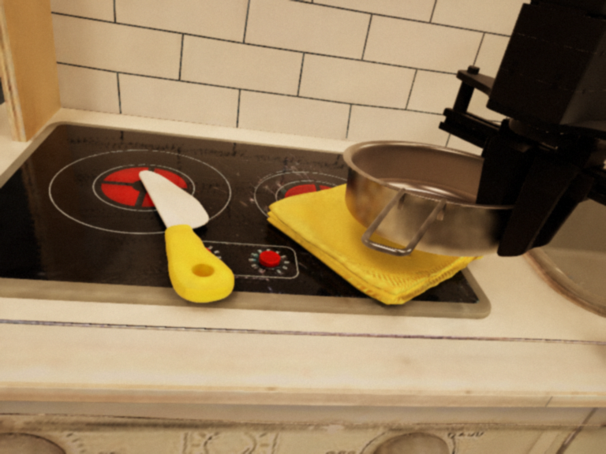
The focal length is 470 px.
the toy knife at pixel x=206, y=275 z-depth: 225 mm
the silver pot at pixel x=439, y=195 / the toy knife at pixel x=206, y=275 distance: 148 mm
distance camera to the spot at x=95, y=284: 216 mm
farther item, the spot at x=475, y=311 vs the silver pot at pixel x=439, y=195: the silver pot at pixel x=439, y=195
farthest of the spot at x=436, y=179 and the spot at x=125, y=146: the spot at x=125, y=146
